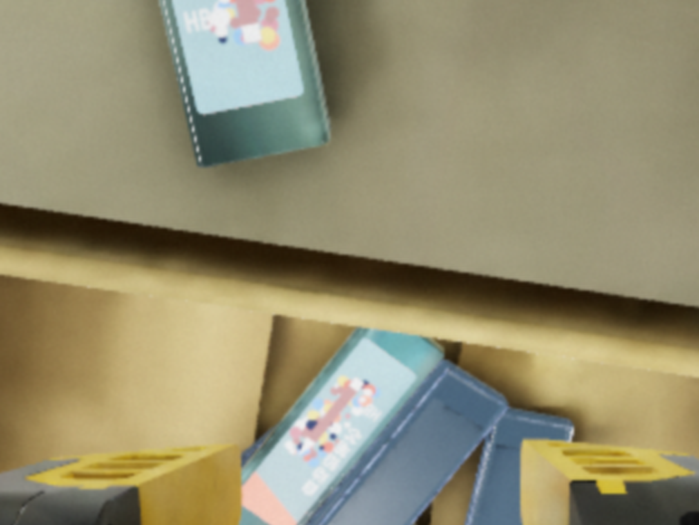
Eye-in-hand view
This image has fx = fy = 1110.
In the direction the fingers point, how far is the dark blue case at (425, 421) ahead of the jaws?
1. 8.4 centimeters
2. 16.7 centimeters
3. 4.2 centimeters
2. 16.7 centimeters
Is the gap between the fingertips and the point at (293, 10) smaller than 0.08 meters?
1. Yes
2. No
2. No
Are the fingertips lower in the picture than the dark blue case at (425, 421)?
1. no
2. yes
2. yes
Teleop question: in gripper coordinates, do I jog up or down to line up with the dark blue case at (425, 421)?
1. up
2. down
2. down
